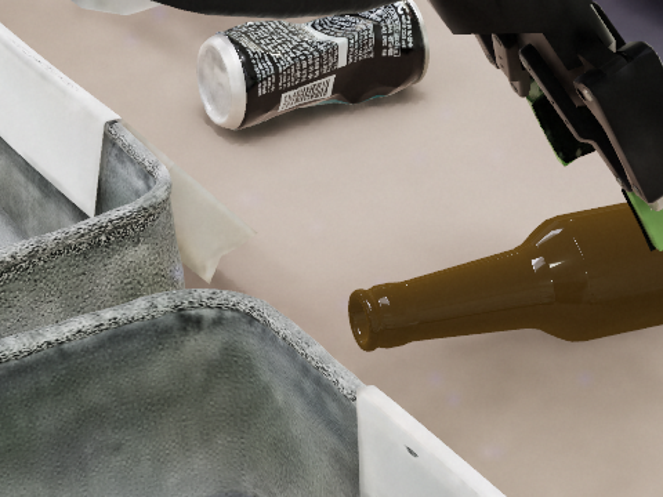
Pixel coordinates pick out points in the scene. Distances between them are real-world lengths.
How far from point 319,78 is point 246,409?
14.14 inches

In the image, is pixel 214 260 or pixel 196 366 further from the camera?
pixel 214 260

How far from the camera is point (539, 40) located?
75.2cm

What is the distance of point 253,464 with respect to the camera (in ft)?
2.275

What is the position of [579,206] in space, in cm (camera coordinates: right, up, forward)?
(11.7, 2.0, 95.5)

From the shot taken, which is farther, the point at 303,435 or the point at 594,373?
the point at 594,373

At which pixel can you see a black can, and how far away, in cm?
[293,62], 100.3 cm

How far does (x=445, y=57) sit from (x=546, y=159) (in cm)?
13.1

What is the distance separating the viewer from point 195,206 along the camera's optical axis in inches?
32.94

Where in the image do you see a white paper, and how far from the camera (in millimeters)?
[207,231], 846 millimeters

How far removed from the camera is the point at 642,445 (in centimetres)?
78.5

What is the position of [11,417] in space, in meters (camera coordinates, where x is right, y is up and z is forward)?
(-0.105, -0.056, 0.661)

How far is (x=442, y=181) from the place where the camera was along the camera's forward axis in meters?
0.977

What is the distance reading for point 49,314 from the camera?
0.740 m

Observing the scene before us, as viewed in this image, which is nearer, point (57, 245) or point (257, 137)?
point (57, 245)

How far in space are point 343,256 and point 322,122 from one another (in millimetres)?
139

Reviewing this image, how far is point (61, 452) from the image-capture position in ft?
2.196

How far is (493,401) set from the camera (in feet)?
2.661

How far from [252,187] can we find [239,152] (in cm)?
3.8
